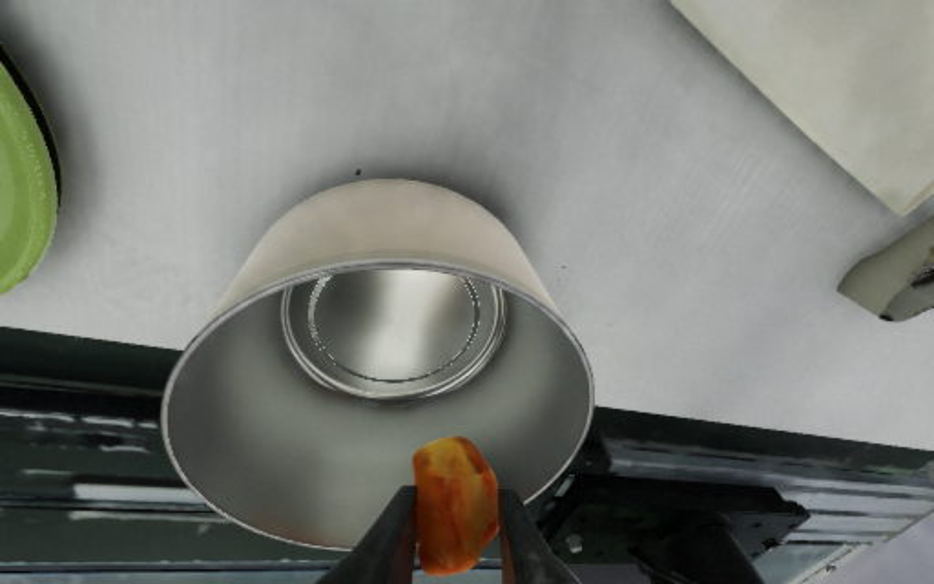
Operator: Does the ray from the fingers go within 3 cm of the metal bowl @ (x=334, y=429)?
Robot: No
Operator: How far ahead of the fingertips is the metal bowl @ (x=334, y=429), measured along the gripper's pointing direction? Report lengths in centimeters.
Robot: Looks like 4.0 cm.
